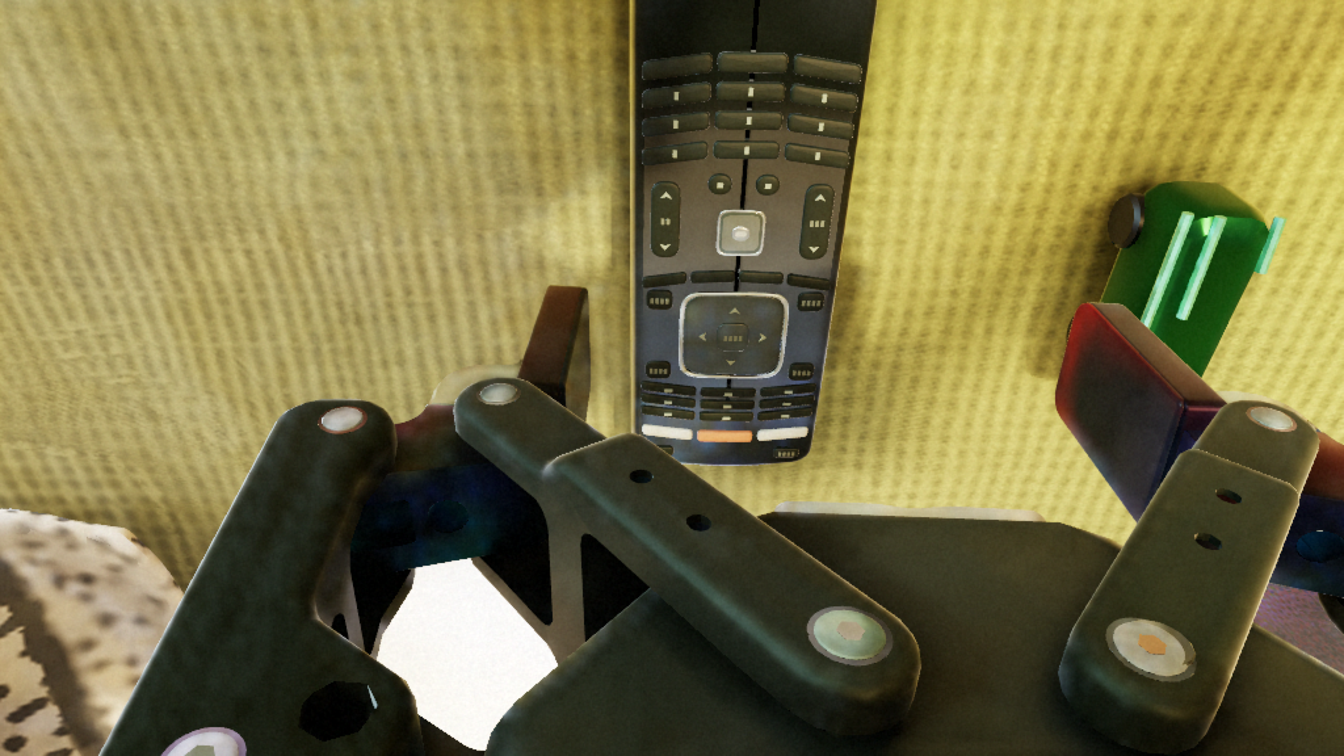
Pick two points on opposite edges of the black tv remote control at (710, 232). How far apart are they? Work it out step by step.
Physical size ≈ 5.1 cm
Edge pixels: (630, 232), (844, 232)
Apparent size = 844 − 630 = 214 px
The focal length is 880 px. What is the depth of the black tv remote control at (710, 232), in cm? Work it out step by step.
Depth = focal length × physical size ÷ apparent size = 880 × 5.1 ÷ 214 = 21.0 cm
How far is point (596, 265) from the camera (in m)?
0.234
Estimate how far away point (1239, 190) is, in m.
0.223
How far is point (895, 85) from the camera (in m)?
0.208
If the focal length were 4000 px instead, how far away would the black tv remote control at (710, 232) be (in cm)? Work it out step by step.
Depth = focal length × physical size ÷ apparent size = 4000 × 5.1 ÷ 214 = 95.3 cm
